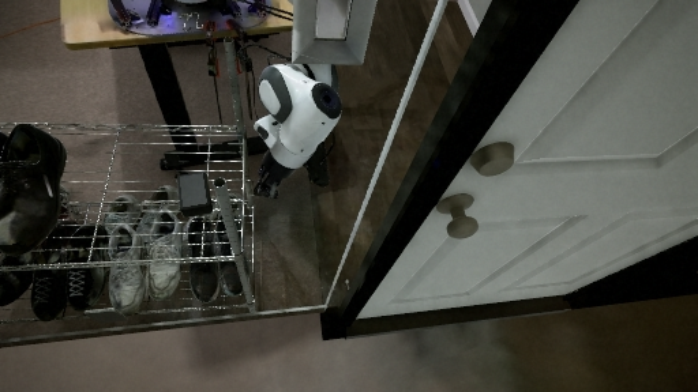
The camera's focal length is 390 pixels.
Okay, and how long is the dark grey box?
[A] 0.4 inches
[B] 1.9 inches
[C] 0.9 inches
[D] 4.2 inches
[D] 4.2 inches
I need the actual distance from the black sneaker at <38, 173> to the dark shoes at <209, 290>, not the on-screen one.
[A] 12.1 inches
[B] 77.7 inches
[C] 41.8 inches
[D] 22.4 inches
[D] 22.4 inches
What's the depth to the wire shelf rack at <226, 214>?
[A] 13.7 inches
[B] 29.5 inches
[B] 29.5 inches
